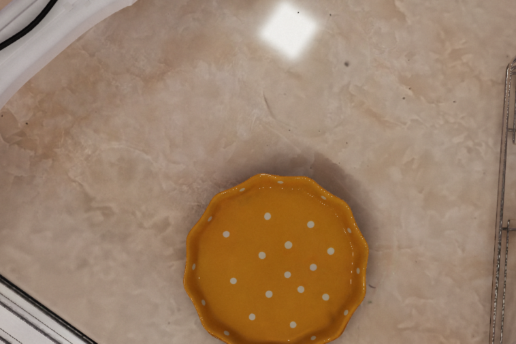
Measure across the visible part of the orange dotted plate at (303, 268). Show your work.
True size ≈ 19.3 cm
Edge pixels: (185, 258), (368, 258)
Size in pixels = 368 - 185 = 183 px
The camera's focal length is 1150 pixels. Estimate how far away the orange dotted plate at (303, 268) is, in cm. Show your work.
Depth = focal length × true size / size in pixels = 1150 × 19.3 / 183 = 121.3 cm
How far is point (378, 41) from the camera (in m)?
1.283
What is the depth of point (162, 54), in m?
1.268
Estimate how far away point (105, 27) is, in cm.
126.6
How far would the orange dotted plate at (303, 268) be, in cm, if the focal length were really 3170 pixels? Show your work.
Depth = focal length × true size / size in pixels = 3170 × 19.3 / 183 = 334.3 cm
